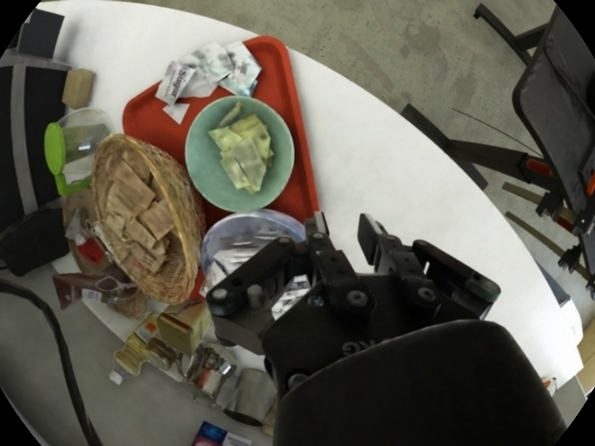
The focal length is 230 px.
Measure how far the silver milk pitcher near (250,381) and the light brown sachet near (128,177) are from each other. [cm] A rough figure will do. About 47 centimetres, straight-line.
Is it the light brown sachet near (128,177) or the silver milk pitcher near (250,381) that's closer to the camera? The light brown sachet is the nearer one.
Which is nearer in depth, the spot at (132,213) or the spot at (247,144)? Looks like the spot at (247,144).
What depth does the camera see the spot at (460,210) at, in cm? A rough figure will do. Close to 25 centimetres.
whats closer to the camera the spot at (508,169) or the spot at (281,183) The spot at (281,183) is nearer.
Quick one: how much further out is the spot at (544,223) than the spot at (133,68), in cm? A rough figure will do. Estimated 70 centimetres.
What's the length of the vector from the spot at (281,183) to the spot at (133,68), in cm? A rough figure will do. approx 31 centimetres
